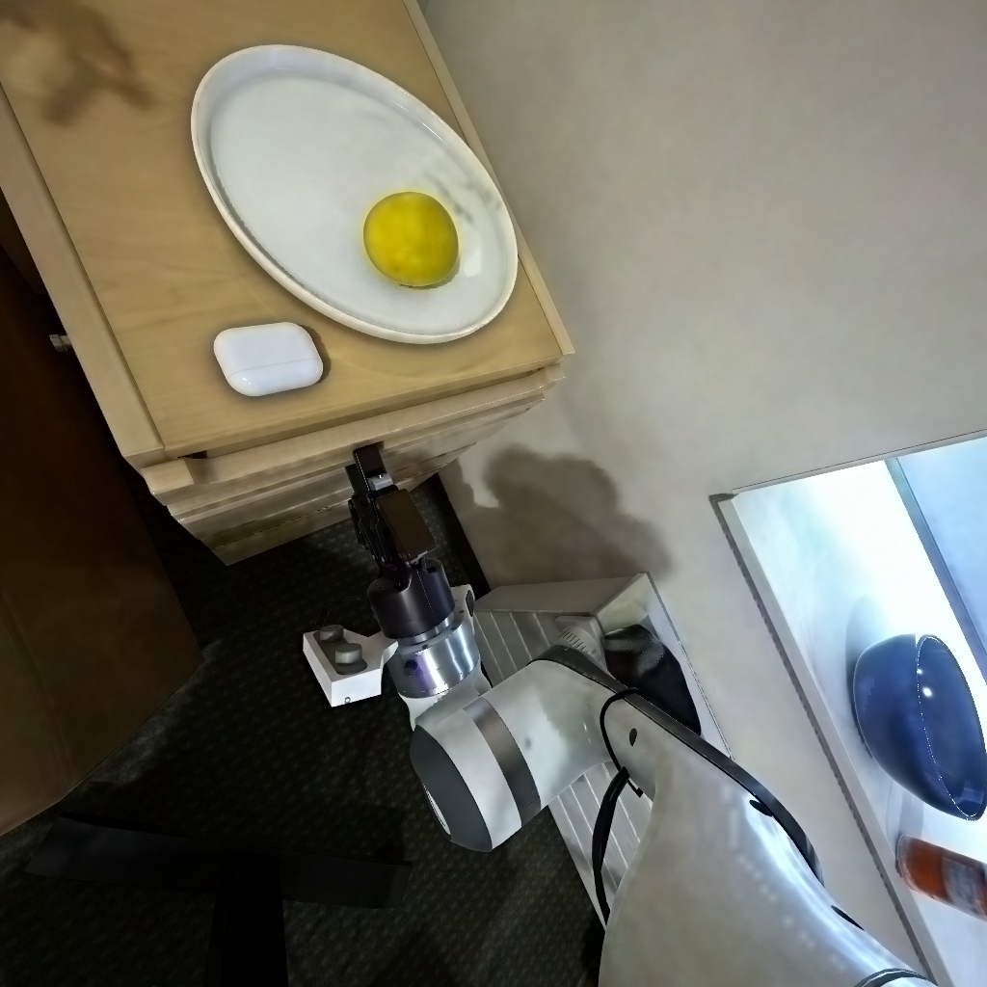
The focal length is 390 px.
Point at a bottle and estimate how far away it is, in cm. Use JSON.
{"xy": [963, 885], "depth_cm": 40.3}
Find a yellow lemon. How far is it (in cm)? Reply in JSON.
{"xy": [416, 246], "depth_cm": 28.9}
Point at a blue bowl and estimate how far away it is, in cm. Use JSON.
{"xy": [912, 736], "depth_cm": 40.9}
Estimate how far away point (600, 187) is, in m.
0.46
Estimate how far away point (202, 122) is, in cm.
27.4
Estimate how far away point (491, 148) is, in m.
0.56
